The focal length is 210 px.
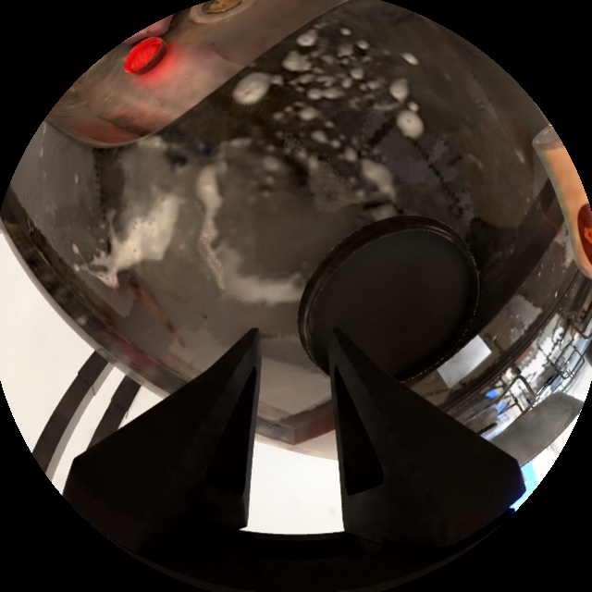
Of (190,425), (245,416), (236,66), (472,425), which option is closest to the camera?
(190,425)

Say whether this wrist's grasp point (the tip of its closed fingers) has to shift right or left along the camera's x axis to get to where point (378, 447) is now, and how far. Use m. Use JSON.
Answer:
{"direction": "right", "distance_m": 0.016}

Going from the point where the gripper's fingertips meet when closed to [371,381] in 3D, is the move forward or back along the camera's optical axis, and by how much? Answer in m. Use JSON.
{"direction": "back", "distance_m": 0.042}

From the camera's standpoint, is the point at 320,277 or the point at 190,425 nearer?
the point at 190,425

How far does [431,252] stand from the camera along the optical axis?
8.1cm

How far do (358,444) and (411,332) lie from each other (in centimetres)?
7.3

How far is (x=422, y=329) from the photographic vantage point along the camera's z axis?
4.18 inches

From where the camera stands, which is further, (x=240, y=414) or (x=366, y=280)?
(x=366, y=280)

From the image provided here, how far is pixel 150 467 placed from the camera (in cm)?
1.8

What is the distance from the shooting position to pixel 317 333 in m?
0.103

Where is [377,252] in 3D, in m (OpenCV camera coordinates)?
(0.034, -0.018, 0.082)

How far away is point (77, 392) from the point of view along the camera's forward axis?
22.5 centimetres

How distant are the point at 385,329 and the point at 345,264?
0.156 ft

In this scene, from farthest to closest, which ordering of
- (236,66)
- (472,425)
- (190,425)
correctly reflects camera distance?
1. (472,425)
2. (236,66)
3. (190,425)

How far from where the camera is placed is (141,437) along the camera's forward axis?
0.024 m

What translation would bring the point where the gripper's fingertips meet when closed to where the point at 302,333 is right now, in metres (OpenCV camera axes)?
(0.004, 0.000, 0.015)

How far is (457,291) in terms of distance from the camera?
91 millimetres

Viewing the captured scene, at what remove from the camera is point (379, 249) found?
81mm

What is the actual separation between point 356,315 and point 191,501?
0.097 metres

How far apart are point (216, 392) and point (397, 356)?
0.110m

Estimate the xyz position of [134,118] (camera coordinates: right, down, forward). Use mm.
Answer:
(-175, -192, 122)

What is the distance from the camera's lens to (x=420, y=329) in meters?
0.106

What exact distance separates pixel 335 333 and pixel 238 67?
0.251 m

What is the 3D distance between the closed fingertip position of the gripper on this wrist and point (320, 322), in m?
0.019

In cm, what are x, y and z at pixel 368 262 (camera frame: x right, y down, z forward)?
(3.0, -1.4, 8.5)

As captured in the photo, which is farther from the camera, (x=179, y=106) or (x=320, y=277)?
(x=179, y=106)

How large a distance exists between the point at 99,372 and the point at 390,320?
52.7 cm
